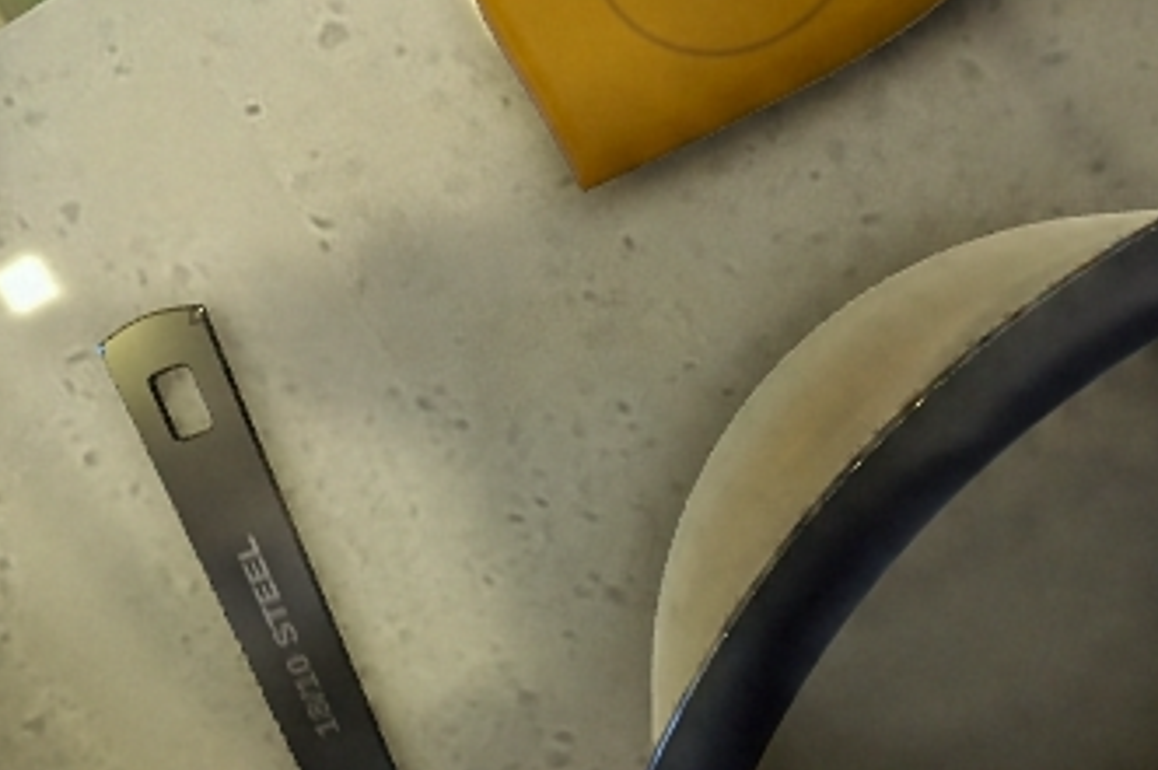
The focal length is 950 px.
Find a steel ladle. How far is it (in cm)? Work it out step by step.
Position in the image: (334, 712)
Opposite edges: (269, 704), (352, 665)
Size in the image = √((352 - 269)² + (704 - 665)²) = 92 px
True size ≈ 1.8 cm
Depth = focal length · true size / size in the image = 950 · 1.8 / 92 = 18.6 cm
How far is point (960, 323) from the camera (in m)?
0.10
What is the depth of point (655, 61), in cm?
16.0
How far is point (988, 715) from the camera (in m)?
0.17
